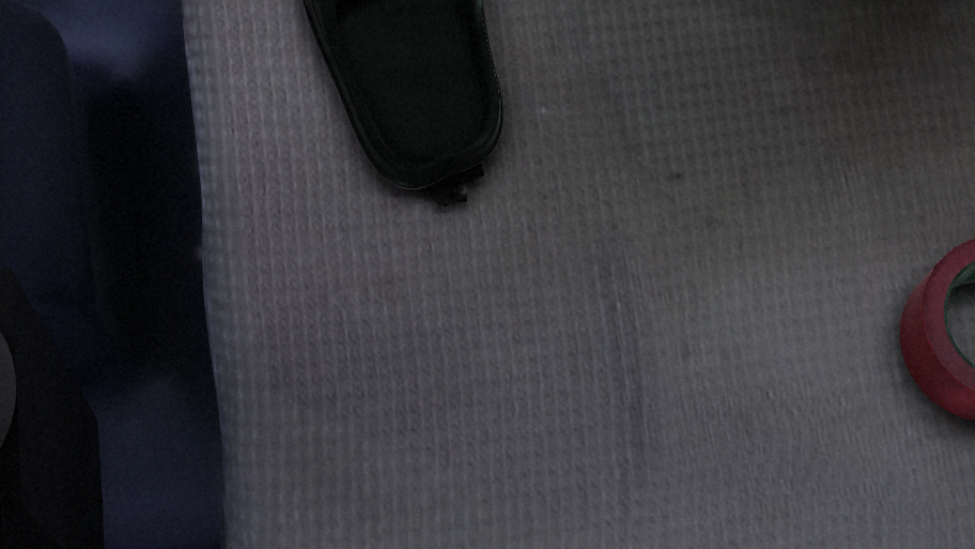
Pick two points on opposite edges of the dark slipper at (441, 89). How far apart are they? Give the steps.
Real span: about 9.3 cm
Edges: (344, 109), (498, 78)
Span in pixels = sqrt((498 - 344)^2 + (109 - 78)^2) = 157 px
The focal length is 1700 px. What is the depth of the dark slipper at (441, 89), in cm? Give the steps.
Depth = focal length * real span / span in pixels = 1700 * 9.3 / 157 = 100.7 cm
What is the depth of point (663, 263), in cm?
101.9
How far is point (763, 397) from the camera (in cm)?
100.4
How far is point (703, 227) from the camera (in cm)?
102.8
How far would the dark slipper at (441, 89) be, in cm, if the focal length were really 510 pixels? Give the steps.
Depth = focal length * real span / span in pixels = 510 * 9.3 / 157 = 30.2 cm
